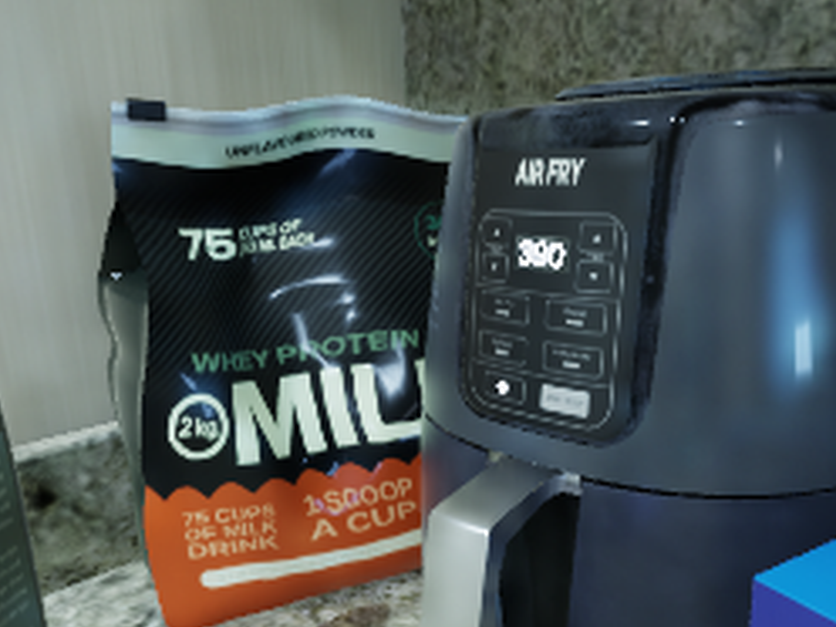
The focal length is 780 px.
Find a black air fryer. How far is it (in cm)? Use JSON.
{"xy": [726, 321], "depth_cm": 28.9}
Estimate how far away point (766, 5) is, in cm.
50.2
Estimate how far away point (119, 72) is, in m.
0.55
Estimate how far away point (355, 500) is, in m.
0.53
